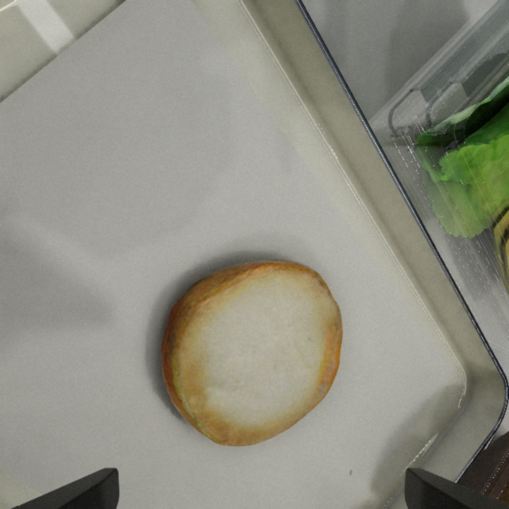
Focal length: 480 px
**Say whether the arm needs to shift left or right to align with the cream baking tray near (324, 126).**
right

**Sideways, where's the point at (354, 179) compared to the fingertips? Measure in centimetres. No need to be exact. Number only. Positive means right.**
+5

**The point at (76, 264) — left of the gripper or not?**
Yep.

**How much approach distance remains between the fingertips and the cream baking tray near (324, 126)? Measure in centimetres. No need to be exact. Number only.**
13

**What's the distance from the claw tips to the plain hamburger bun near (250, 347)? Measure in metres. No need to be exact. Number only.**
0.09

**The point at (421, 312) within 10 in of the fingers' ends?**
Yep.

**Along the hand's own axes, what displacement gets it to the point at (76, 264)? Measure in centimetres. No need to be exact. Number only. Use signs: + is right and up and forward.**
-8, +5, +7

